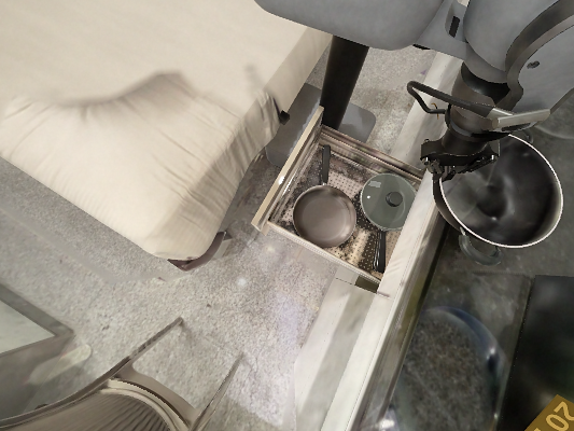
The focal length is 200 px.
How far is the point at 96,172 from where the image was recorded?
0.665 metres

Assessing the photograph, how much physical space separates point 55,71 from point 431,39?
1.183 meters

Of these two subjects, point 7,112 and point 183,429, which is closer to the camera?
point 183,429

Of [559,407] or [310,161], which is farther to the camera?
[310,161]

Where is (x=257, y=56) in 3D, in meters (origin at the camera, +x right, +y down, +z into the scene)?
(-0.106, -0.599, 0.760)

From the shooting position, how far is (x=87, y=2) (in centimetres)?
82.6

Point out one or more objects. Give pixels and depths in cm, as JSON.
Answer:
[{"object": "black frying pan", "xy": [381, 261], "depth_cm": 66.4}]

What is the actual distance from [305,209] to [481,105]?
648 mm

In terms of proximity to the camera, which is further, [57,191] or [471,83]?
[57,191]

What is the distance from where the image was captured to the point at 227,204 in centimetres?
79.8

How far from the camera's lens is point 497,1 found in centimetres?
12.1

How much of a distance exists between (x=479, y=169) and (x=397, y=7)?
0.455 meters

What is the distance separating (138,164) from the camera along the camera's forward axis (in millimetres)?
670

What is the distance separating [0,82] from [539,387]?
1671 mm

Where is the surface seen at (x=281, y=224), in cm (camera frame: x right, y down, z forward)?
(-1.7, 3.4, 78.3)

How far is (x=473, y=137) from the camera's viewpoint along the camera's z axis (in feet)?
0.691

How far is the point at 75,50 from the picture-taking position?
775mm

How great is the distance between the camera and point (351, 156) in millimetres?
797
